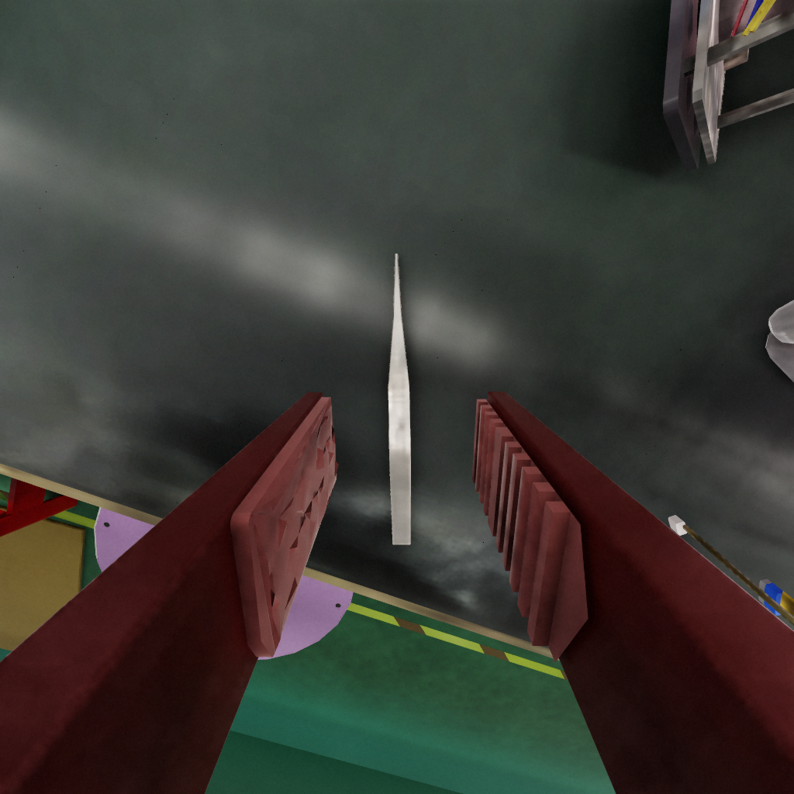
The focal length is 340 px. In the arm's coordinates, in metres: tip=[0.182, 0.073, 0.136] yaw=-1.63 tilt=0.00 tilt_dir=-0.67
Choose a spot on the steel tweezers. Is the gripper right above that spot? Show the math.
Steel tweezers: pixel (398, 422)
Going straight down, the gripper lands at: (404, 379)
Offset right in the picture ≈ -0.003 m
Offset up in the picture ≈ -0.018 m
Picture right, in the arm's axes = (cos(yaw), sin(yaw)) = (cos(-1.63), sin(-1.63)) = (-0.059, -0.998)
Picture up, in the arm's axes = (-sin(yaw), cos(yaw)) = (0.998, -0.059)
Move = offset right * picture right + offset up * picture up = -0.003 * (-0.059, -0.998) + (-0.018) * (0.998, -0.059) = (-0.018, 0.004) m
Goal = tip + move = (0.182, 0.073) + (-0.018, 0.004) = (0.164, 0.077) m
Distance to move = sqrt((-0.018)^2 + 0.004^2) = 0.018 m
Lined up (within 0.02 m)? 0.018 < 0.02, so yes
